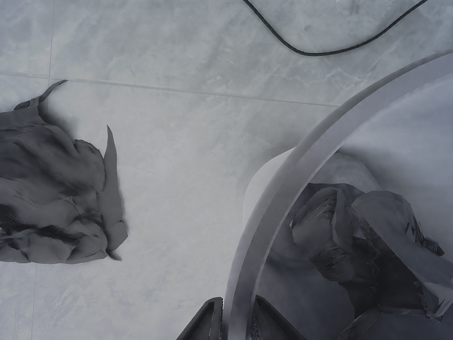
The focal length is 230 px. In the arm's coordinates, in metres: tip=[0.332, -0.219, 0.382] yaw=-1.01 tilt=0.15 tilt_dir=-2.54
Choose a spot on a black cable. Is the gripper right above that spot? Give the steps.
Black cable: at (287, 44)
Going straight down, the gripper lands at: (227, 199)
Error right in the picture ≈ 0.111 m
Error up in the picture ≈ 0.288 m
Picture right, in the arm's axes = (cos(yaw), sin(yaw)) = (cos(-1.01), sin(-1.01)) = (0.532, -0.847)
Picture up, in the arm's axes = (-sin(yaw), cos(yaw)) = (0.847, 0.532)
Move = error right × picture right + error up × picture up = 0.111 × (0.532, -0.847) + 0.288 × (0.847, 0.532) = (0.303, 0.059) m
New position = tip + move = (0.332, -0.219) + (0.303, 0.059) = (0.635, -0.160) m
Distance to move = √(0.303² + 0.059²) = 0.309 m
Lined up (within 0.02 m)? 0.309 ≥ 0.02, so no
